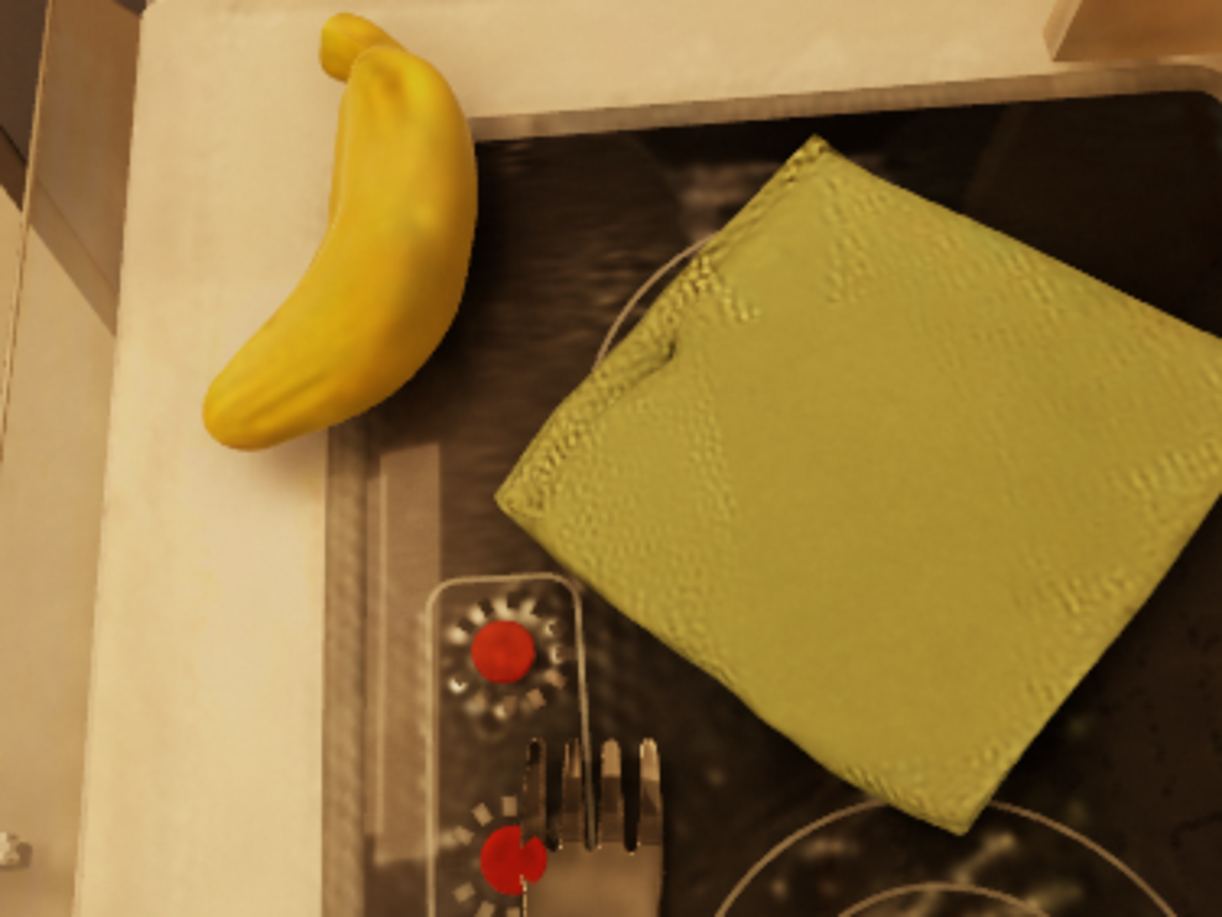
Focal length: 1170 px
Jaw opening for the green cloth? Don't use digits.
One hundred six millimetres.

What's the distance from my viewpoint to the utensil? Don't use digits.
One hundred ninety-eight millimetres.

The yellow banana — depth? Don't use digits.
Two hundred eighteen millimetres.

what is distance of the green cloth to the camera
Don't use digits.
Two hundred seven millimetres.

